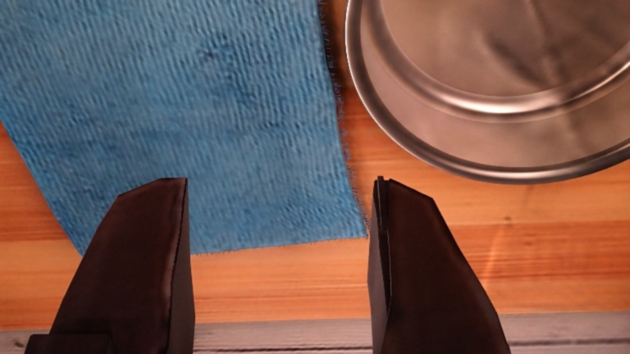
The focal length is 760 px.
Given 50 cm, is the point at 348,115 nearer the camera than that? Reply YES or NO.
YES

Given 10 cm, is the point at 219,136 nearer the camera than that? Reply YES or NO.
NO

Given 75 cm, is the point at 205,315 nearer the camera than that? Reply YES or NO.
YES

